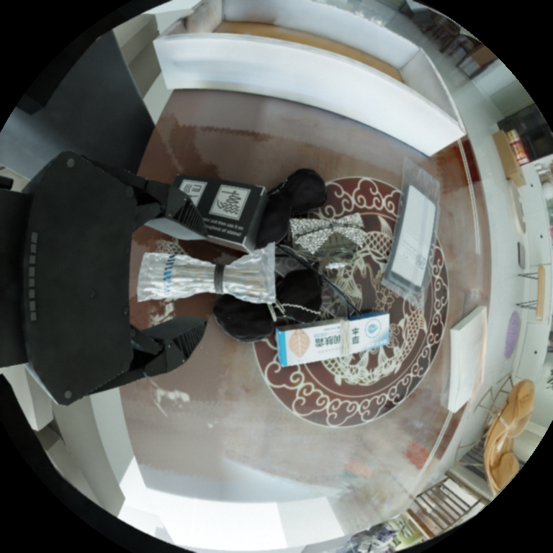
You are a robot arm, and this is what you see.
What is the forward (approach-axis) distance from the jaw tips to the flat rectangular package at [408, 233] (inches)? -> Approx. 5 inches.
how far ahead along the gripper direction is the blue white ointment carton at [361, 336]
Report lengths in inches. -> Approx. 3 inches.
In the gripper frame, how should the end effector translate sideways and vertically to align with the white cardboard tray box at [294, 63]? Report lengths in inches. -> 4 inches right, then 11 inches up.
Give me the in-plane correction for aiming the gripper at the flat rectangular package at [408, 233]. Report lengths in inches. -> 10 inches right, then 3 inches up.
